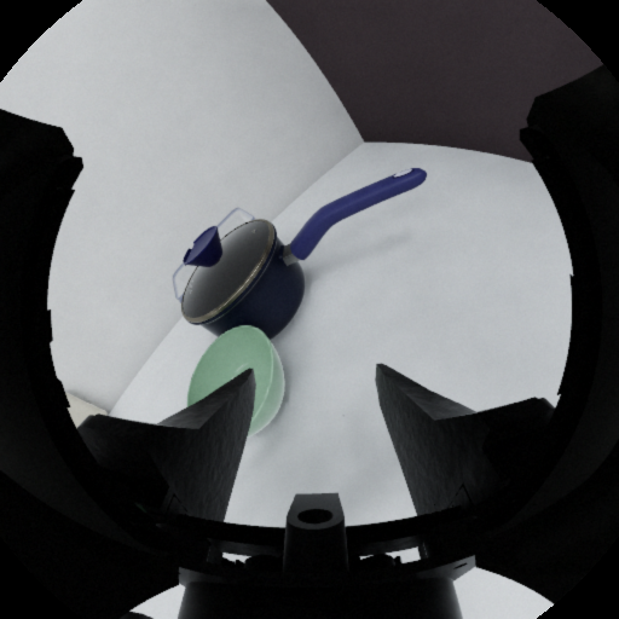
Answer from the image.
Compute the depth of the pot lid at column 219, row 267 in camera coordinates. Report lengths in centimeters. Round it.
~29 cm.
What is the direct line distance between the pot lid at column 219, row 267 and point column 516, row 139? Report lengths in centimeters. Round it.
~44 cm.
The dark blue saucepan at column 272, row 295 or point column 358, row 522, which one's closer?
Point column 358, row 522.
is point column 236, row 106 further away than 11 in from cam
Yep.
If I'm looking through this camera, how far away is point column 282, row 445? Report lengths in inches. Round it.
~9 in.
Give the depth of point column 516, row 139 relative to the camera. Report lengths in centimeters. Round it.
~23 cm.
